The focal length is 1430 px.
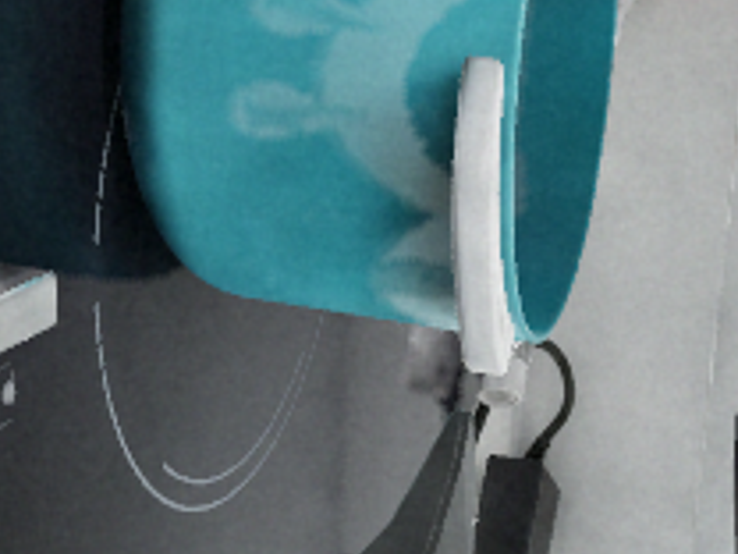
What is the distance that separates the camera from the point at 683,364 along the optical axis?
27.70 inches

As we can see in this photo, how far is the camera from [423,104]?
0.258m

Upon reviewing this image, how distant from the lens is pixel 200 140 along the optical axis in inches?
10.85

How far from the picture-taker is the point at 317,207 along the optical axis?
275 millimetres

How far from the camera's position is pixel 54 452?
283 millimetres

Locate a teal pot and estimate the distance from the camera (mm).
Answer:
[324, 154], 268 mm

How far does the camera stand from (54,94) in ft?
0.880

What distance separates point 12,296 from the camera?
222mm

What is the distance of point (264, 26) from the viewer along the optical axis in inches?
10.46

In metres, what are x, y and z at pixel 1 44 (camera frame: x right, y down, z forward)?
(-0.059, -0.038, 0.251)

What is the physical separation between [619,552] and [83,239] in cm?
51.6

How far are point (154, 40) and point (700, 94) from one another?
1.451ft

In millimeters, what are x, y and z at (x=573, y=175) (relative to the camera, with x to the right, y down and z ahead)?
(51, -26, 357)
